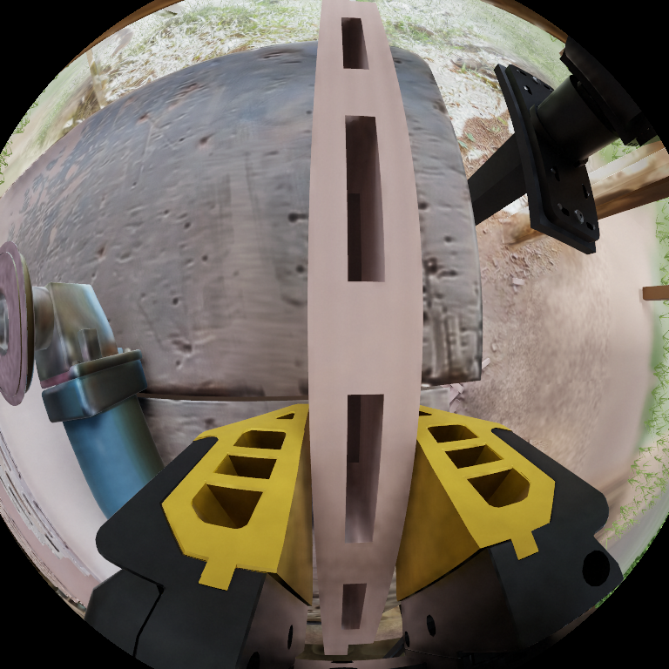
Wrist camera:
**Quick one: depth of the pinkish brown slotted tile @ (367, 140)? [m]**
0.059 m

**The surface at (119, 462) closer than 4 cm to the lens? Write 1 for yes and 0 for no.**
0

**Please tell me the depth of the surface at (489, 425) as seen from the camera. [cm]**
5.6 cm

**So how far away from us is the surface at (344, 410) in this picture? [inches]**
2.0 in

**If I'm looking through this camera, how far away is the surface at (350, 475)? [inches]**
3.5 in

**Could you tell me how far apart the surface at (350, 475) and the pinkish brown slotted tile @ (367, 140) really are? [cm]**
11.1 cm

